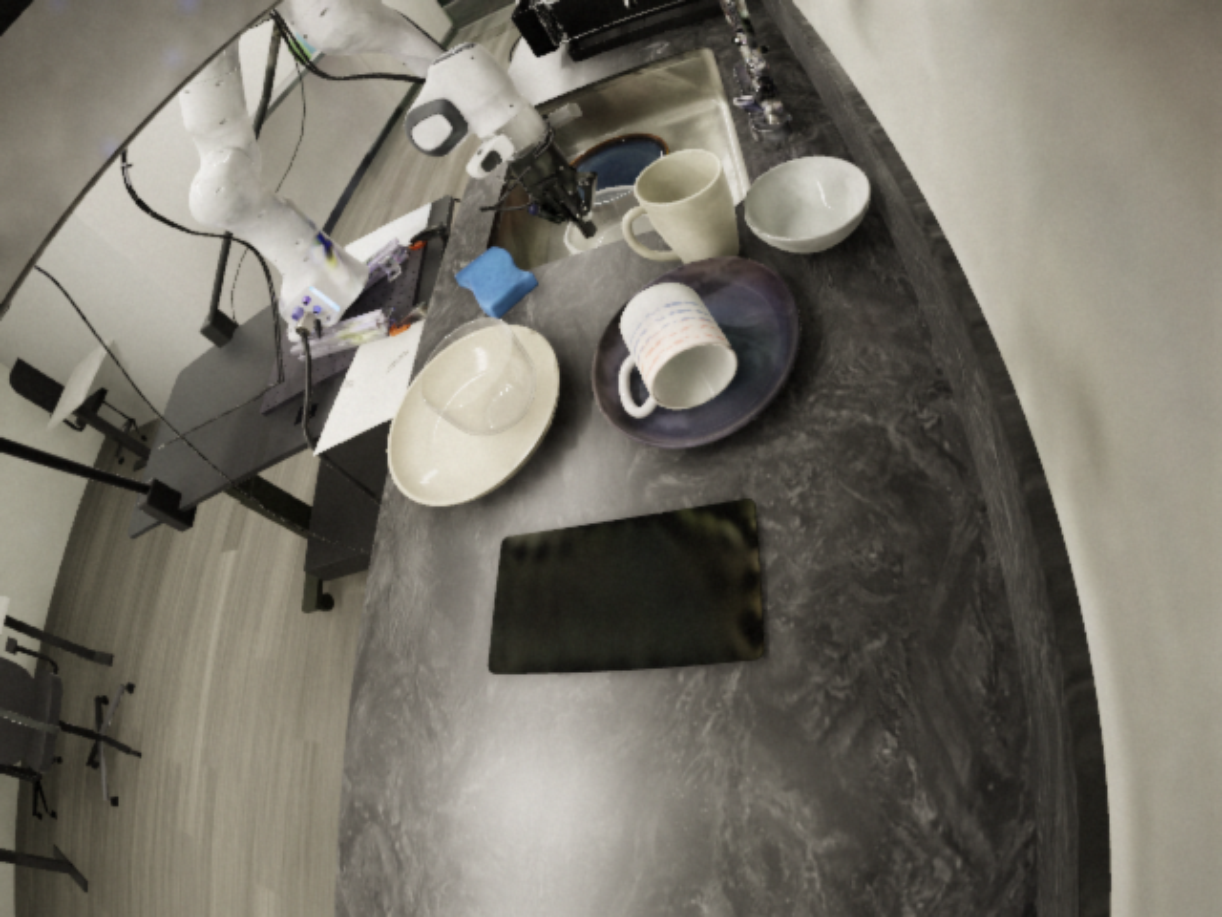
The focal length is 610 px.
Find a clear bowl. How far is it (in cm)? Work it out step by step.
Pixel: (489, 398)
Edges: (444, 418), (520, 342)
Size in the image = sqrt((520 - 444)^2 + (418 - 342)^2) = 107 px
Actual size: about 10.4 cm
Distance = focal length * actual size / size in the image = 610 * 10.4 / 107 = 59.3 cm
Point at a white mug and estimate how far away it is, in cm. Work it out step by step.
Pixel: (699, 354)
Edges: (659, 285), (685, 408)
Size in the image = sqrt((685 - 659)^2 + (408 - 285)^2) = 126 px
Actual size: about 11.4 cm
Distance = focal length * actual size / size in the image = 610 * 11.4 / 126 = 55.2 cm
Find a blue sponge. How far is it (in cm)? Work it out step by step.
Pixel: (499, 293)
Edges: (475, 298), (515, 264)
Size in the image = sqrt((515 - 475)^2 + (298 - 264)^2) = 52 px
Actual size: about 6.8 cm
Distance = focal length * actual size / size in the image = 610 * 6.8 / 52 = 79.8 cm
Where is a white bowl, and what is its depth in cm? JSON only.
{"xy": [814, 211], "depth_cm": 60.7}
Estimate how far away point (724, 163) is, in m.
0.932
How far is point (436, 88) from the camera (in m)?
0.694
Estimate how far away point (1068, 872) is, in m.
0.213
